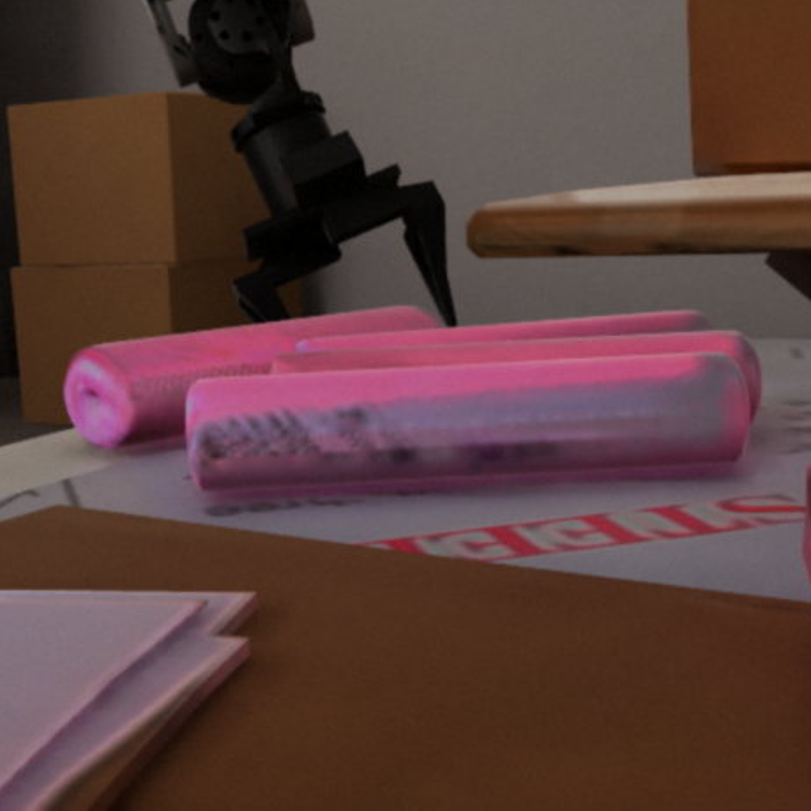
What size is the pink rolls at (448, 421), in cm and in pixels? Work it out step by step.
Actual size ≈ 12.0 cm
Edge pixels: (185, 436), (748, 406)
Apparent size = √((748 − 185)² + (436 − 406)²) = 564 px
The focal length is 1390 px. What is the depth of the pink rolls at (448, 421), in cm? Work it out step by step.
Distance from the camera = focal length × actual size / apparent size = 1390 × 12.0 / 564 = 29.6 cm
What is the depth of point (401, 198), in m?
0.838
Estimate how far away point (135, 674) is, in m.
0.172
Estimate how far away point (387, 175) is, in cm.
83.7
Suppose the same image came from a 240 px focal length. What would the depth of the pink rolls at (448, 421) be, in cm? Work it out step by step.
Distance from the camera = focal length × actual size / apparent size = 240 × 12.0 / 564 = 5.1 cm
